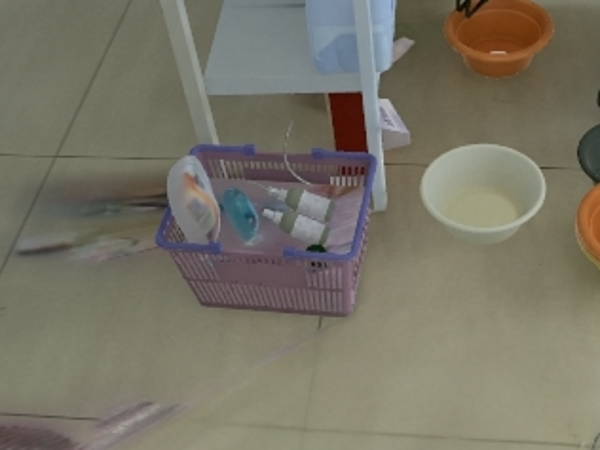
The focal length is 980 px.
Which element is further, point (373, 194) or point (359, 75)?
point (373, 194)

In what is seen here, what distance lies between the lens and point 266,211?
7.044 feet

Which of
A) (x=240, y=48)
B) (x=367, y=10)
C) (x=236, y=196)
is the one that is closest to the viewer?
(x=367, y=10)

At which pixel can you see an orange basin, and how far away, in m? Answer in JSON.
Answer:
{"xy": [500, 40], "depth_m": 2.825}

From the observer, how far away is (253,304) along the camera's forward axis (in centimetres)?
224.4

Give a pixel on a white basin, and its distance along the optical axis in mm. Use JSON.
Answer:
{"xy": [452, 190], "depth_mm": 2400}

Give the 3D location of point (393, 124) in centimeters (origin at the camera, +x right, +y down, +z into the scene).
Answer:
(24.5, -26.2, 254.6)

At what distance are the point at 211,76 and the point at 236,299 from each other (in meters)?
0.50

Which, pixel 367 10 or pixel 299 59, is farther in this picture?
pixel 299 59

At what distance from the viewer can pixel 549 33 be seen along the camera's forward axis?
263.7 centimetres

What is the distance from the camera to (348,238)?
214.3cm

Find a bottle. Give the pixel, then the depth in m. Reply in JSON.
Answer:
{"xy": [306, 207], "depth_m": 2.174}

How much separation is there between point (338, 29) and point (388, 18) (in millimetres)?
107

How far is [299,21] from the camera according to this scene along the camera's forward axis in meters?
2.35

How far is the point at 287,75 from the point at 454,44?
649 mm

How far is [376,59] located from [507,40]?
32.49 inches

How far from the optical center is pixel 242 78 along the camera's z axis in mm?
2225

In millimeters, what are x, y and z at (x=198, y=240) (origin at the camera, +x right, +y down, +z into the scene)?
(-213, 32, 2077)

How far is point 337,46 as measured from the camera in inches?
83.73

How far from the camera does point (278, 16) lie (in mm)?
2372
